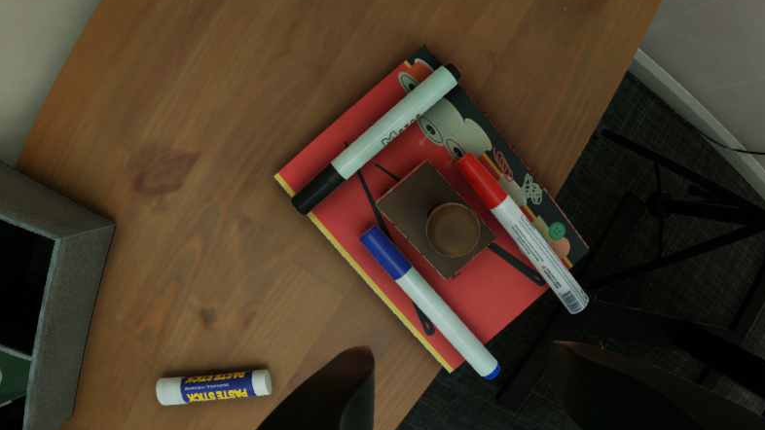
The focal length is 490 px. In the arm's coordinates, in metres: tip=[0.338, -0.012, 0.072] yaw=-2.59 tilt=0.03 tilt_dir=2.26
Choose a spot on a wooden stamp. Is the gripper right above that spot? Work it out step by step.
Wooden stamp: at (428, 229)
Spot straight below the gripper: (416, 265)
Offset right in the picture ≈ -0.002 m
Offset up in the picture ≈ 0.033 m
Picture right, in the arm's axes = (cos(yaw), sin(yaw)) = (cos(-2.59), sin(-2.59)) = (-0.852, -0.524)
Picture up, in the arm's axes = (-sin(yaw), cos(yaw)) = (0.524, -0.852)
Move = offset right × picture right + offset up × picture up = -0.002 × (-0.852, -0.524) + 0.033 × (0.524, -0.852) = (0.019, -0.027) m
New position = tip + move = (0.338, -0.012) + (0.019, -0.027) = (0.357, -0.039) m
Distance to move = √(0.019² + (-0.027)²) = 0.033 m
Lined up (within 0.02 m)? 0.033 ≥ 0.02, so no
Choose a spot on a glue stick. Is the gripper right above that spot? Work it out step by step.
Glue stick: at (262, 383)
Spot straight below the gripper: (416, 265)
Offset right in the picture ≈ -0.101 m
Offset up in the picture ≈ -0.084 m
Picture right, in the arm's axes = (cos(yaw), sin(yaw)) = (cos(-2.59), sin(-2.59)) = (-0.852, -0.524)
Picture up, in the arm's axes = (-sin(yaw), cos(yaw)) = (0.524, -0.852)
Move = offset right × picture right + offset up × picture up = -0.101 × (-0.852, -0.524) + (-0.084) × (0.524, -0.852) = (0.042, 0.124) m
New position = tip + move = (0.338, -0.012) + (0.042, 0.124) = (0.380, 0.112) m
Distance to move = √(0.042² + 0.124²) = 0.131 m
Lined up (within 0.02 m)? 0.131 ≥ 0.02, so no
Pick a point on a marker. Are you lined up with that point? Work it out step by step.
Marker: at (517, 221)
Spot straight below the gripper: (416, 265)
Offset right in the picture ≈ 0.062 m
Offset up in the picture ≈ 0.031 m
Picture right, in the arm's axes = (cos(yaw), sin(yaw)) = (cos(-2.59), sin(-2.59)) = (-0.852, -0.524)
Picture up, in the arm's axes = (-sin(yaw), cos(yaw)) = (0.524, -0.852)
Move = offset right × picture right + offset up × picture up = 0.062 × (-0.852, -0.524) + 0.031 × (0.524, -0.852) = (-0.037, -0.059) m
New position = tip + move = (0.338, -0.012) + (-0.037, -0.059) = (0.301, -0.071) m
Distance to move = √((-0.037)² + (-0.059)²) = 0.070 m
Lined up (within 0.02 m)? 0.070 ≥ 0.02, so no
